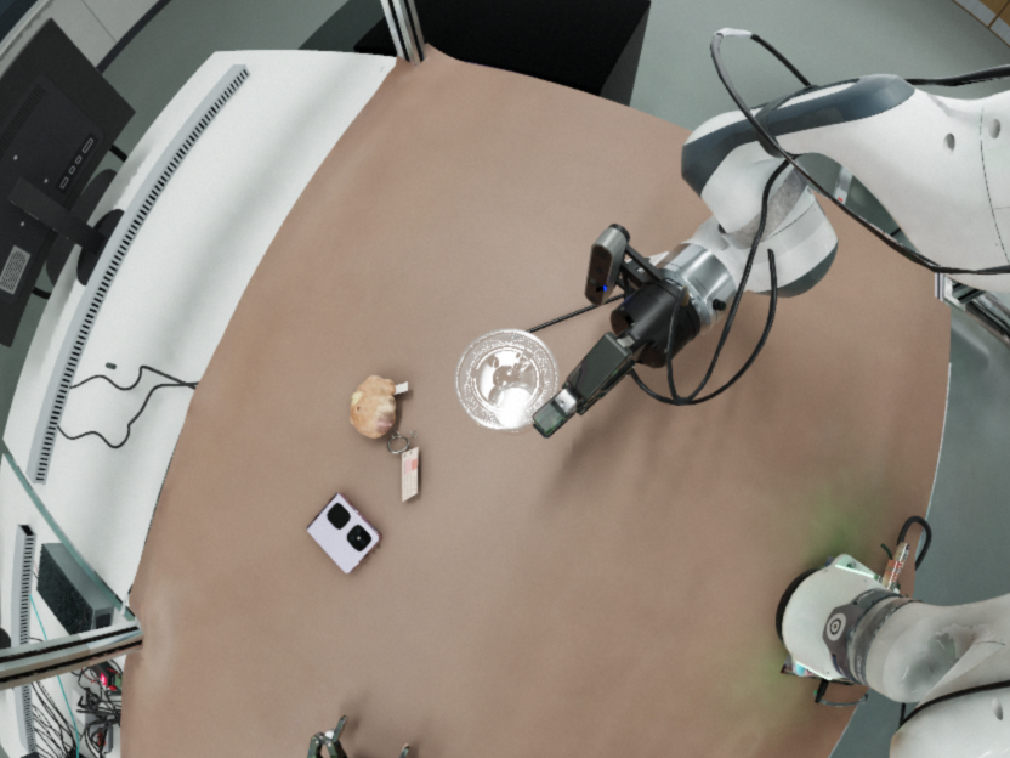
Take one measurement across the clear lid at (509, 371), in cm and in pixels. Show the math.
True size ≈ 10.1 cm
Endpoints: (473, 420), (537, 336)
Size in the image = sqrt((537 - 473)^2 + (420 - 336)^2) = 106 px
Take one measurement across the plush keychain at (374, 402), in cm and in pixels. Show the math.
True size ≈ 7.6 cm
Endpoints: (362, 433), (384, 379)
Size in the image = sqrt((384 - 362)^2 + (433 - 379)^2) = 58 px
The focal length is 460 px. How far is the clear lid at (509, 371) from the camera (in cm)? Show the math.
Depth = focal length * true size / size in the image = 460 * 10.1 / 106 = 43.8 cm
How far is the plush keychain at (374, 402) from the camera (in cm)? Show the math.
Depth = focal length * true size / size in the image = 460 * 7.6 / 58 = 60.3 cm
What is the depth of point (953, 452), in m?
1.286
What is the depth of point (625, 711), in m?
0.512
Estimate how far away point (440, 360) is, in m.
0.617
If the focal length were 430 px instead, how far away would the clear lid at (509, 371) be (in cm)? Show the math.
Depth = focal length * true size / size in the image = 430 * 10.1 / 106 = 41.0 cm
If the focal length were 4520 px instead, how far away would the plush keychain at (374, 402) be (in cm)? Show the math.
Depth = focal length * true size / size in the image = 4520 * 7.6 / 58 = 592.3 cm
